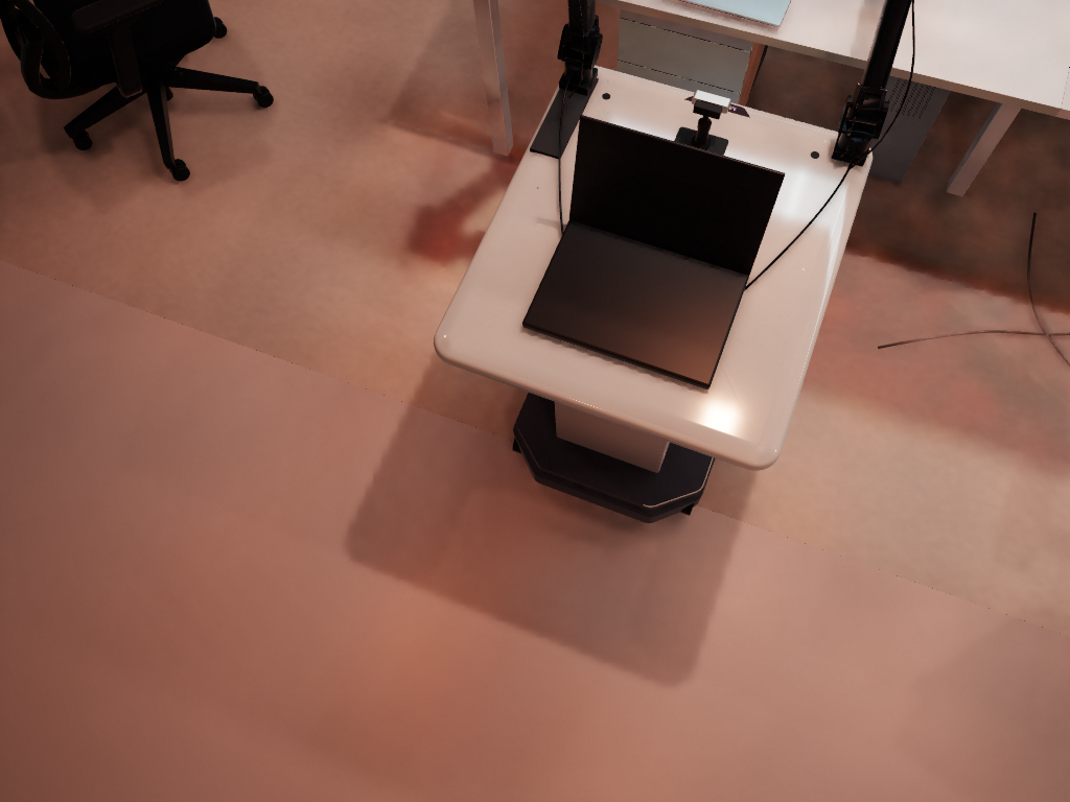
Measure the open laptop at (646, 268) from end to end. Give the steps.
Real size ≈ 40.6 cm
Edges: (620, 360), (683, 144)
Size in the image = √((683 - 620)² + (360 - 144)²) = 225 px
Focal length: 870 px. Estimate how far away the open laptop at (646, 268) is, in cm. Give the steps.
Distance = focal length · real size / size in the image = 870 · 40.6 / 225 = 157.0 cm
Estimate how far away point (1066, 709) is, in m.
2.079
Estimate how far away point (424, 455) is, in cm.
241.1
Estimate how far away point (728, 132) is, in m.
1.871
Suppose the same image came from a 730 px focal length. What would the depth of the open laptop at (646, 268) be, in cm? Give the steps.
Distance = focal length · real size / size in the image = 730 · 40.6 / 225 = 131.7 cm
